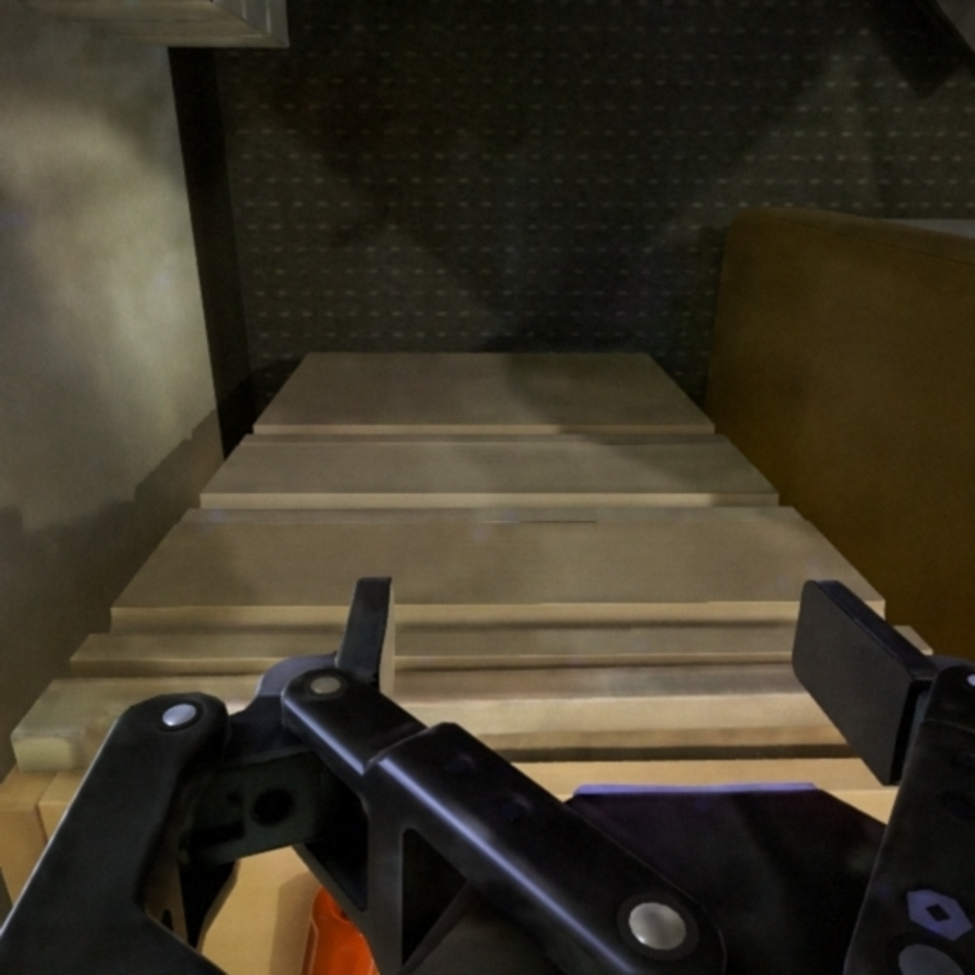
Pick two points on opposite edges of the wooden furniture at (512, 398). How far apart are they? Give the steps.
Physical span ~ 38.2 cm
Endpoints: (274, 398), (690, 398)
Span in the image = 690 - 274 = 416 px
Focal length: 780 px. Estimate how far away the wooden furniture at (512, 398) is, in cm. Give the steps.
Depth = focal length * physical span / span in the image = 780 * 38.2 / 416 = 71.6 cm
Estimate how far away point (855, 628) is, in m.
0.137
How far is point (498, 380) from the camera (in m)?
0.773
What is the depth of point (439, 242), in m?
0.915
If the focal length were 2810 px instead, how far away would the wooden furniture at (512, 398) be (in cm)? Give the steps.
Depth = focal length * physical span / span in the image = 2810 * 38.2 / 416 = 258.0 cm
